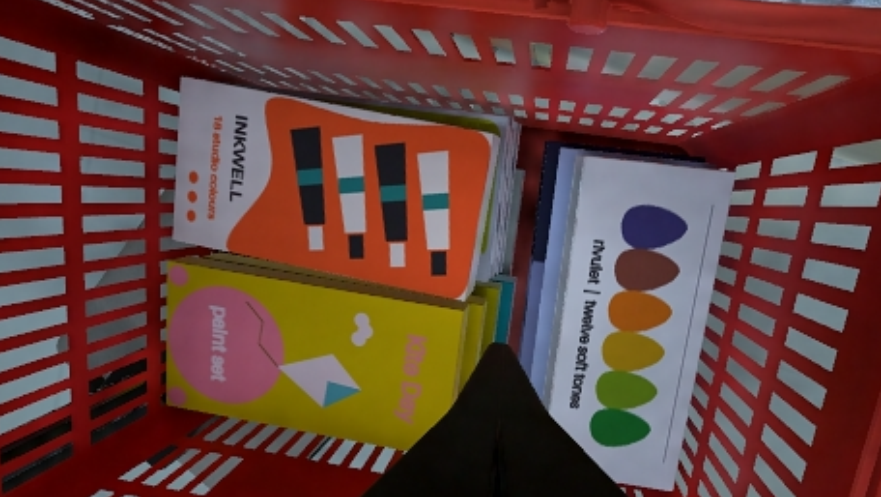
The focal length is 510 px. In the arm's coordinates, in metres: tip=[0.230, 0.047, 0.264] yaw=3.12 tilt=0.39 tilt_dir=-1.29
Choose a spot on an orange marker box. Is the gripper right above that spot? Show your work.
Orange marker box: at (393, 169)
Going straight down, the gripper lands at: (544, 232)
Error right in the image ~ -0.099 m
Error up in the image ~ 0.043 m
Image right, in the arm's axes = (cos(yaw), sin(yaw)) = (cos(3.12), sin(3.12)) = (-1.000, 0.022)
Image up, in the arm's axes = (-sin(yaw), cos(yaw)) = (-0.022, -1.000)
Move = error right * image right + error up * image up = -0.099 * (-1.000, 0.022) + 0.043 * (-0.022, -1.000) = (0.098, -0.045) m
Goal = tip + move = (0.230, 0.047) + (0.098, -0.045) = (0.328, 0.002) m
Length of the move = sqrt(0.098**2 + (-0.045)**2) = 0.108 m
Lined up (within 0.02 m)? 0.108 >= 0.02, so no
